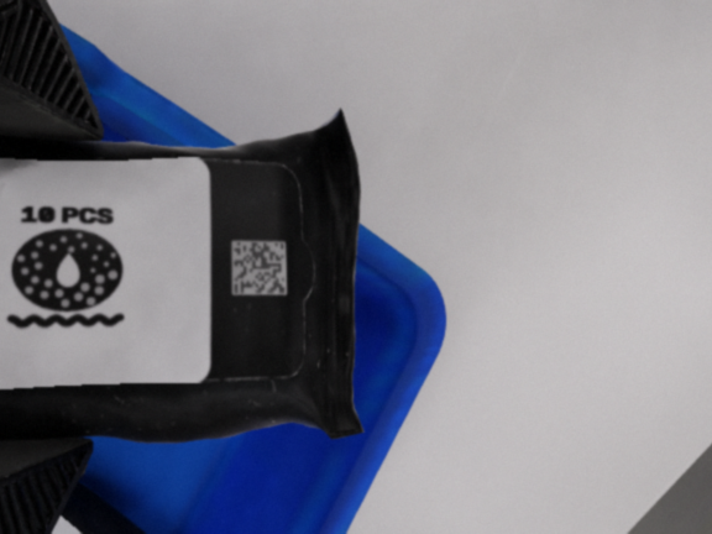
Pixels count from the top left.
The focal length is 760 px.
Q1. What depth would a depth sensor at the camera report for the surface at [145, 163] (mm)?
A1. 178mm, roughly.

Q2. nearer the camera? the surface at [482, 449] or the black packet at [10, 246]
A2. The black packet at [10, 246] is nearer the lens.

Q3. How far off is the surface at [450, 224] from whoever took this picture (mm)?
A3. I'd estimate 383mm.

Q4. Figure out the depth difference between the surface at [438, 203] and the closer surface at [62, 267]
Report lengths in mm.
A4. 214mm behind.

Q5. So is the surface at [319, 63] further from the camera than 200mm, would you say? Reply YES or NO.
A5. YES

Q6. Estimate the true distance between the surface at [450, 224] and the black packet at [10, 246]. Report lengths in mm.
A6. I'd say 254mm.

Q7. From this vantage point, how far off is the surface at [312, 263] (mm)?
A7. Roughly 191mm from the viewpoint.

